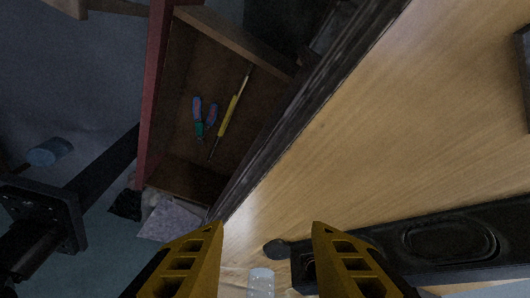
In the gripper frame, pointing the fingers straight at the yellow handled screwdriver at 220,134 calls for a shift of 4.7 inches to the left and 3.5 inches down.
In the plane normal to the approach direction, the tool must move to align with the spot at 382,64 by 3.4 inches to the right and 3.8 inches up.
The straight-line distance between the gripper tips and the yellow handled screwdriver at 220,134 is 15.1 inches.
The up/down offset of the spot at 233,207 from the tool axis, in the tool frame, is 4.0 inches down.
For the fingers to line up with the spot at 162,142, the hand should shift 10.2 inches to the left.
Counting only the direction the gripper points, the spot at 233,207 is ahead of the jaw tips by 4.4 inches.
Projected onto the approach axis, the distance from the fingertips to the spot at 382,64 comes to 2.6 inches.
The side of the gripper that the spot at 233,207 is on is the left.
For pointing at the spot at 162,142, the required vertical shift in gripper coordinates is down.
